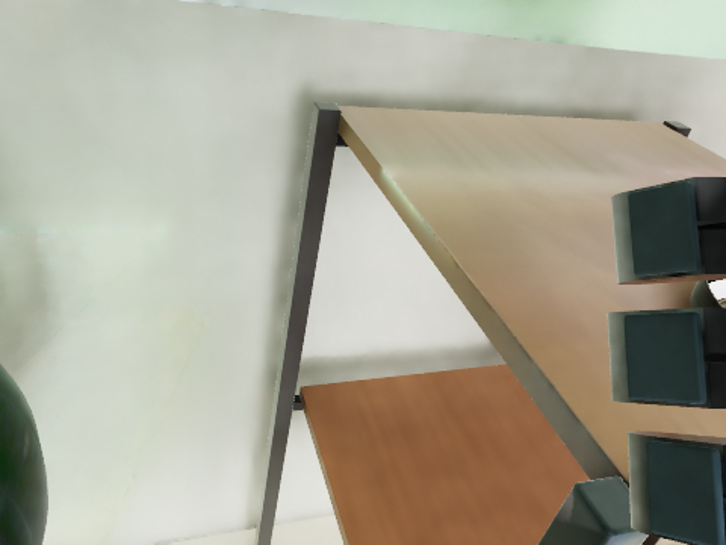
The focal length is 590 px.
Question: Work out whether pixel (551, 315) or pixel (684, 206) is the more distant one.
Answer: pixel (551, 315)

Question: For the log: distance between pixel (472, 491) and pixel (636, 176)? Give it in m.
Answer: 0.332 m

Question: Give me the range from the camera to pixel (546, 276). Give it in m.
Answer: 0.317 m

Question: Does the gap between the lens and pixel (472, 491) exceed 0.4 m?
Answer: yes

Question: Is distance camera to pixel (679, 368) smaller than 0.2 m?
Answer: yes

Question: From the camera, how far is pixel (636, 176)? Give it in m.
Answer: 0.467 m

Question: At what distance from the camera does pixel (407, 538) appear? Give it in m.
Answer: 0.533 m

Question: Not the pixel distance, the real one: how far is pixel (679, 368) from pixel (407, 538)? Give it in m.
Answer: 0.442 m

